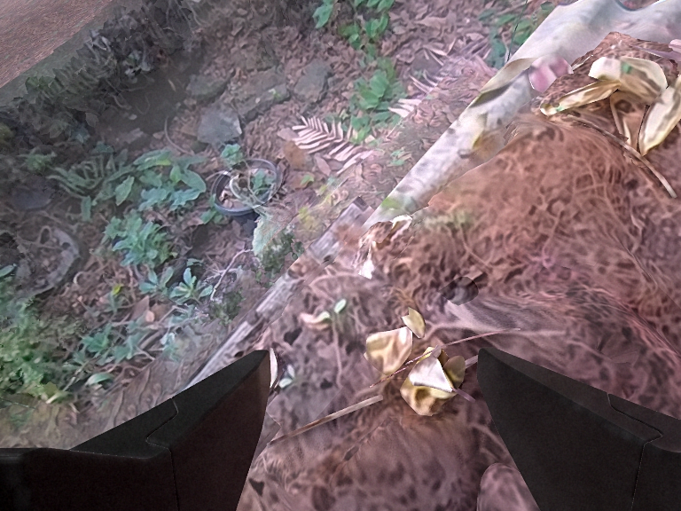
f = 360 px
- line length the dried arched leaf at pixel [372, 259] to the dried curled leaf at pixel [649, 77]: 294 millimetres.
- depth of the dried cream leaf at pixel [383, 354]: 250 millimetres.
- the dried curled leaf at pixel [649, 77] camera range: 318 millimetres.
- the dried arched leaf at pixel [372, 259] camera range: 296 millimetres.
